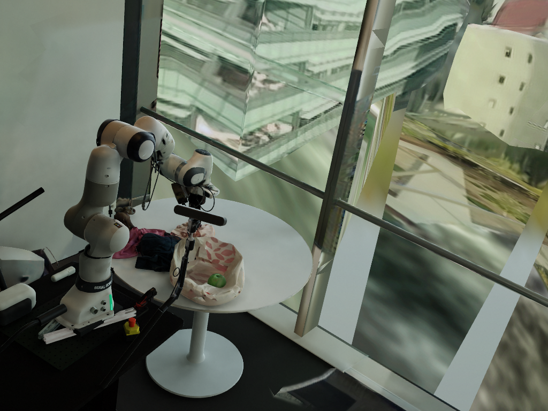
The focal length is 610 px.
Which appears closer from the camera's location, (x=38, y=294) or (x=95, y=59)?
(x=38, y=294)

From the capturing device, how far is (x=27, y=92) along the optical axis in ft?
10.526

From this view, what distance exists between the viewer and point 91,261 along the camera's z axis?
2126 millimetres

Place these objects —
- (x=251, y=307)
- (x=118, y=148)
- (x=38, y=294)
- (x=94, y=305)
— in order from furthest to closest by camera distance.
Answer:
1. (x=251, y=307)
2. (x=38, y=294)
3. (x=94, y=305)
4. (x=118, y=148)

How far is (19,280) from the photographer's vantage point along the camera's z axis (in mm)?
3007

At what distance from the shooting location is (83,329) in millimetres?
2146

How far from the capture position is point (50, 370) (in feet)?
6.648

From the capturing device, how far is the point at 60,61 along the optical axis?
10.802 ft

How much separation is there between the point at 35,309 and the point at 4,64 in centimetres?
141.4

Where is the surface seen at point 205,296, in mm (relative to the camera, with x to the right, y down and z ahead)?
(-276, 367, 2465)

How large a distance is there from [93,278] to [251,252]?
3.080ft

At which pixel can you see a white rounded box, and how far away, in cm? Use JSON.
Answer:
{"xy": [12, 298], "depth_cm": 218.2}

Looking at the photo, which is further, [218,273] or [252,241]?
[252,241]

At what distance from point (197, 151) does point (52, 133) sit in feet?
4.578

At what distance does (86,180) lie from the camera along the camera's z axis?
2.030 meters

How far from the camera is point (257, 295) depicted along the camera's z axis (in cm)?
263.5

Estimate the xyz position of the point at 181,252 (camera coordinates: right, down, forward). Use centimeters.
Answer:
(-39.6, 20.1, 261.2)

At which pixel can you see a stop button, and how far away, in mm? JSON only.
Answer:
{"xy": [134, 327], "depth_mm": 2202}

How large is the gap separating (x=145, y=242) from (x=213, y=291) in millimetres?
419
